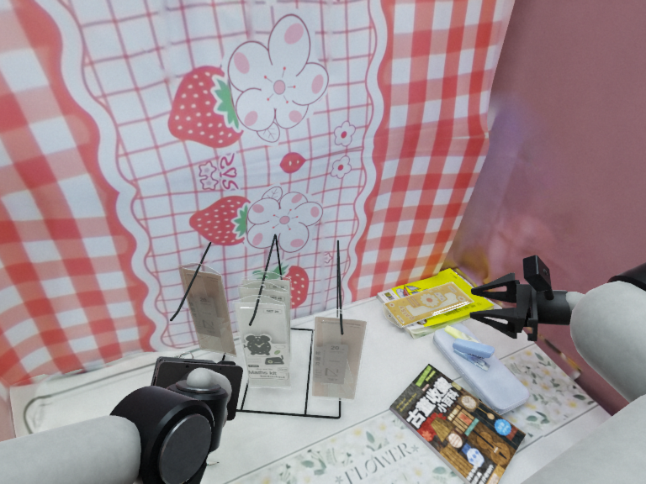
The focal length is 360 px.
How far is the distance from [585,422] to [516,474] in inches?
7.75

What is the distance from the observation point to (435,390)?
0.716 m

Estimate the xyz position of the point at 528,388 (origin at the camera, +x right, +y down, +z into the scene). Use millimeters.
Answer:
(426, 306, 746)

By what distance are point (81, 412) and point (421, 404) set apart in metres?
0.649

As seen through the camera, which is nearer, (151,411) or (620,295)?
(151,411)

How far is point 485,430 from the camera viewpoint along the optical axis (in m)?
0.655

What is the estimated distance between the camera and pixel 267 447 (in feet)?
2.063

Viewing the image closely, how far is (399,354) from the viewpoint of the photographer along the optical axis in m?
0.805

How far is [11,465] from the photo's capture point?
6.97 inches

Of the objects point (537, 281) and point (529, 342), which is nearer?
point (537, 281)

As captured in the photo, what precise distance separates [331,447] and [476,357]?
1.172 ft

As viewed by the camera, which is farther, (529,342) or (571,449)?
(529,342)

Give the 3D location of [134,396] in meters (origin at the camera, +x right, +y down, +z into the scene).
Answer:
(-0.146, 0.120, 0.271)

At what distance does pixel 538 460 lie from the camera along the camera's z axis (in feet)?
2.068

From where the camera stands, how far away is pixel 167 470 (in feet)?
0.787

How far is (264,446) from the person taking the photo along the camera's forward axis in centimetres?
63.0

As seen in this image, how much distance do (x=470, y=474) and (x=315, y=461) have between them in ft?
0.856
